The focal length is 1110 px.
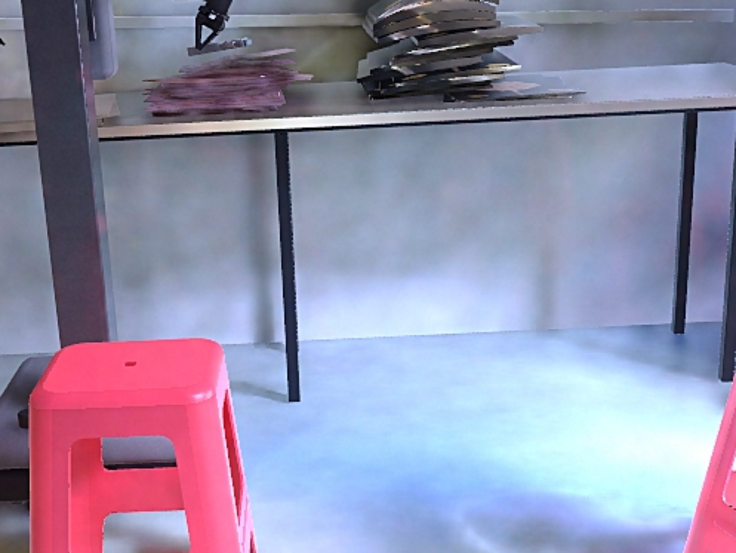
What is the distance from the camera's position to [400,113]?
2450mm

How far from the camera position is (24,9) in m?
2.004

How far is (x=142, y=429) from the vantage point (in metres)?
1.689

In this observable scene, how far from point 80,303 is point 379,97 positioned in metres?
0.880

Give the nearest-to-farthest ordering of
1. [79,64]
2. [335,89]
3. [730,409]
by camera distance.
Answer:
[730,409] → [79,64] → [335,89]

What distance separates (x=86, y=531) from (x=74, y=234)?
56.8cm

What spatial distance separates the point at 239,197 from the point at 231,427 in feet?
4.015

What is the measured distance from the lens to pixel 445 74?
101.57 inches

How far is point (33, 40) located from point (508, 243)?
1.582m

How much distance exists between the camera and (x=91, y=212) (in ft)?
6.953

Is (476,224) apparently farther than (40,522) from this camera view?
Yes

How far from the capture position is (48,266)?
10.197 feet

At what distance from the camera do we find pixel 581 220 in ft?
10.437

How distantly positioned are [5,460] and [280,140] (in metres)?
0.964

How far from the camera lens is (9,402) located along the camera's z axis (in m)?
2.302

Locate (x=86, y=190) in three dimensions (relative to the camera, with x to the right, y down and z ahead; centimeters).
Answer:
(-54.0, -16.5, 210.6)

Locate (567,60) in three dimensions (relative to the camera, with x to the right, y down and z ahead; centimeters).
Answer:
(53.6, -58.2, 305.0)

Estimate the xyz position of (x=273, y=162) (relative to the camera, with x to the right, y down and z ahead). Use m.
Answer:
(-0.263, -0.316, 3.070)

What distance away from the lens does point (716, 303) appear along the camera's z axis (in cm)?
328.1

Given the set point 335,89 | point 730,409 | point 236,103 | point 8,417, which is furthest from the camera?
point 335,89

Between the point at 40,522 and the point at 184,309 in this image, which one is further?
the point at 184,309

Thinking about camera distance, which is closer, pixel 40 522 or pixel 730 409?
pixel 40 522

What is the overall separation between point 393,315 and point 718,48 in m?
1.140
